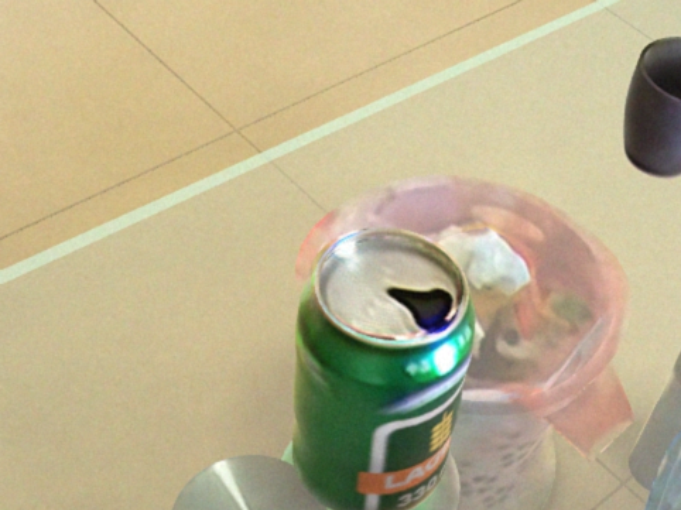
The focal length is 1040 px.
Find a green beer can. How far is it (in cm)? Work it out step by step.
Location: (385, 404)
Edge pixels: (295, 356), (461, 390)
Apparent span = sqrt((461 - 295)^2 + (390 - 356)^2) = 169 px
True span ≈ 6.2 cm
Distance from the camera = focal length * true span / apparent span = 1040 * 6.2 / 169 = 38.2 cm
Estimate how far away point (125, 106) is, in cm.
120.9
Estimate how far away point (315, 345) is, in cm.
35.9
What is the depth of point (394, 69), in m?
1.316
